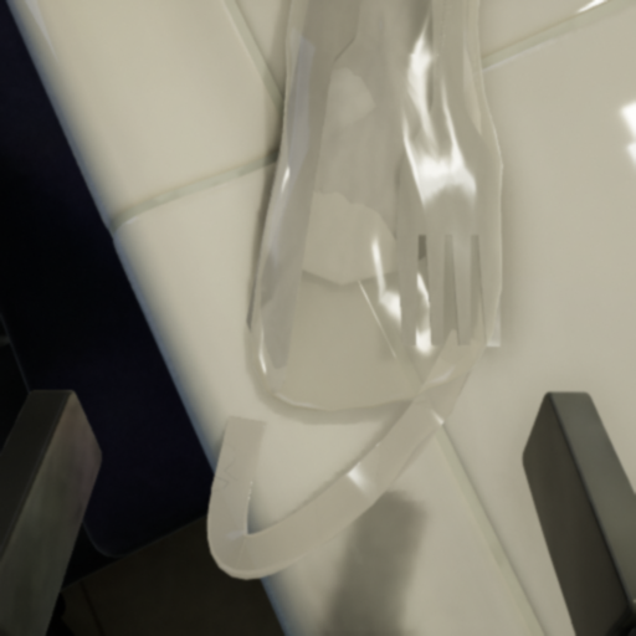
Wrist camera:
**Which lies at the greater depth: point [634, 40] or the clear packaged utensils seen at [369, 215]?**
point [634, 40]

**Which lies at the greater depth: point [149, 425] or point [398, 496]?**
point [149, 425]

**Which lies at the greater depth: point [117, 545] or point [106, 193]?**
point [117, 545]

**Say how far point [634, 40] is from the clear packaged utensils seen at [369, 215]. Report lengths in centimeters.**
8.9 cm

